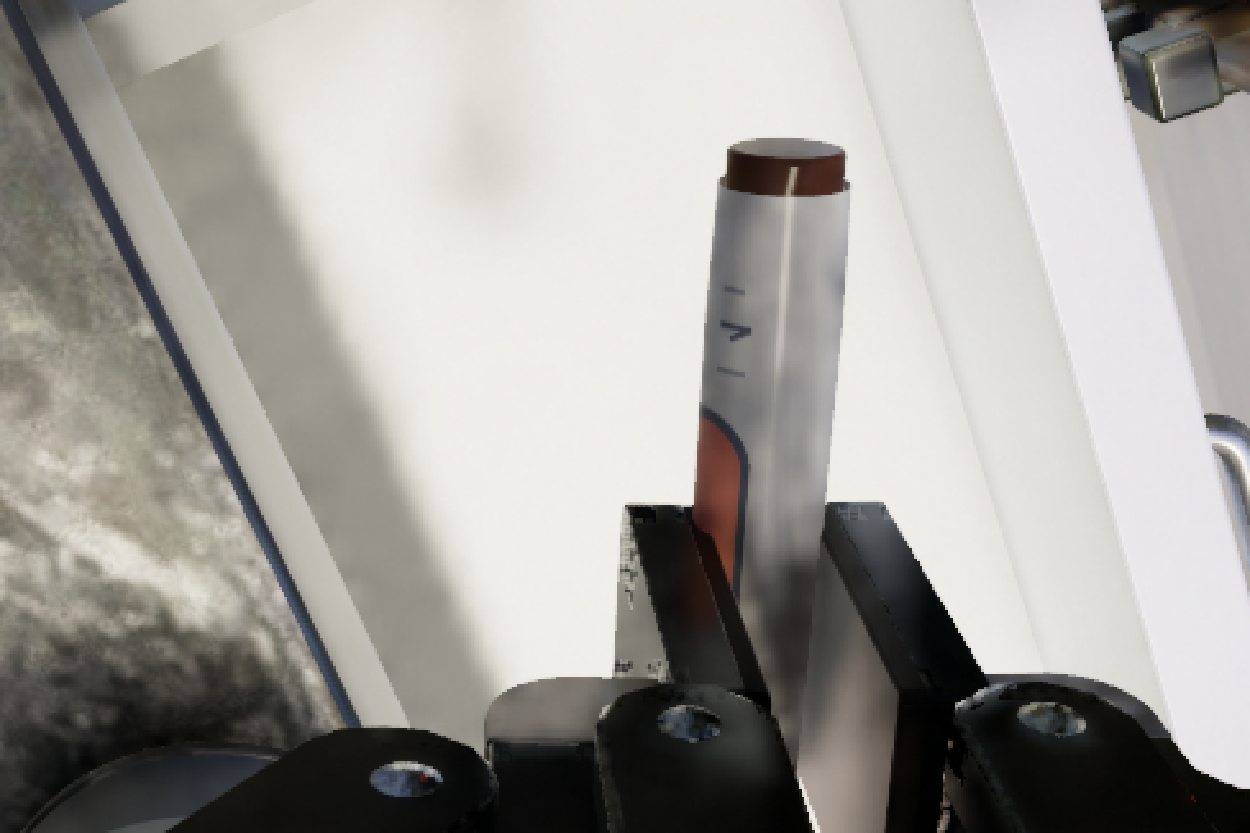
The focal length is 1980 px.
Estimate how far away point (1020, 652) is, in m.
0.512
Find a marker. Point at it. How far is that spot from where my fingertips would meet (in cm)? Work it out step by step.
Where the fingertips would meet: at (737, 615), depth ~ 17.0 cm
Marker: at (744, 444), depth ~ 15.3 cm
Forward = object depth - fingertip depth = 15.3 - 17.0 = -1.7 cm
Right of the fingertips ~ -0.2 cm
Down from the fingertips ~ -1.3 cm
Distance = sqrt(forward**2 + right**2 + down**2) = sqrt((-1.7)**2 + (-0.2)**2 + (-1.3)**2) = 2.1 cm
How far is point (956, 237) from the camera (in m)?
0.399
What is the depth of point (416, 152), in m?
0.457
